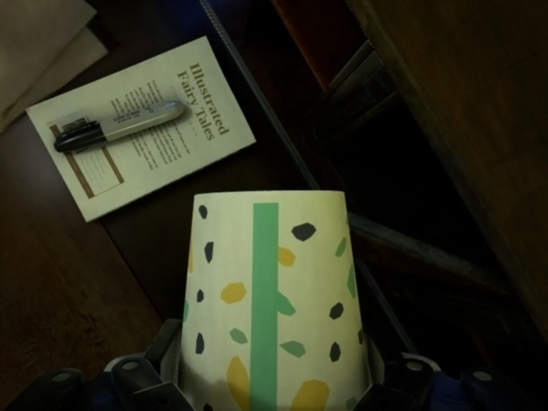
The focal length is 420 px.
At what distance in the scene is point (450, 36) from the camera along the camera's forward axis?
9.77 inches

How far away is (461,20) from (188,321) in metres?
0.233

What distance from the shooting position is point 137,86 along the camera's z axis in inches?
17.25

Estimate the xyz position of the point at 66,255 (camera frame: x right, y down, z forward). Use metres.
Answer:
(-0.225, 0.054, 0.450)

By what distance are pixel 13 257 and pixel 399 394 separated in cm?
46.1

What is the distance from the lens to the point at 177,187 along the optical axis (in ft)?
1.530

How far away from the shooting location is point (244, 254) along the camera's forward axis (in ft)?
0.444

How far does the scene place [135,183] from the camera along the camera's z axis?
1.436 feet

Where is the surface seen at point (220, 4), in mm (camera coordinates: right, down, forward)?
(-62, -234, 483)

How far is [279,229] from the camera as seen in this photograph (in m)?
0.135

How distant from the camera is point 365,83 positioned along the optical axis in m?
0.298

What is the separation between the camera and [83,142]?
1.362 feet

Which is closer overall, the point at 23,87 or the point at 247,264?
the point at 247,264

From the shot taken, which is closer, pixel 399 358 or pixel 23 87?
pixel 399 358

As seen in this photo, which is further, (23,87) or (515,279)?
(23,87)

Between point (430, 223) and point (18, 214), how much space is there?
46.9cm

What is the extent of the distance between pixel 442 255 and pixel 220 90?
29.9cm
